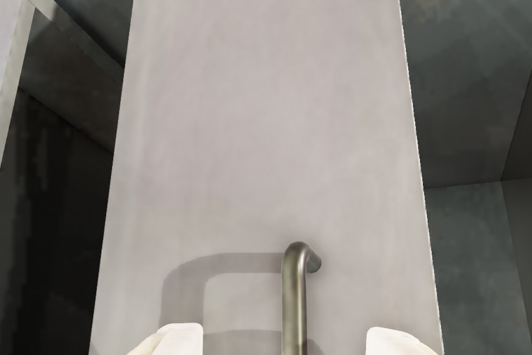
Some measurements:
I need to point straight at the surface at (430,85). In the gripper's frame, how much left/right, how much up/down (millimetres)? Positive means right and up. [161, 101]
